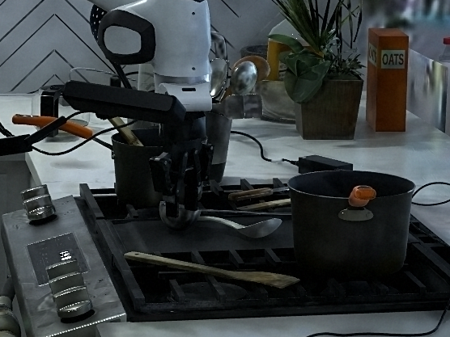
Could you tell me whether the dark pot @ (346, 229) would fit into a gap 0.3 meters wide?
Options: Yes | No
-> Yes
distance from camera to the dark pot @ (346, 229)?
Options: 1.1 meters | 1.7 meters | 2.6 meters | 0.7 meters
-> 2.6 meters
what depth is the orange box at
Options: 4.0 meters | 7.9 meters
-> 4.0 meters
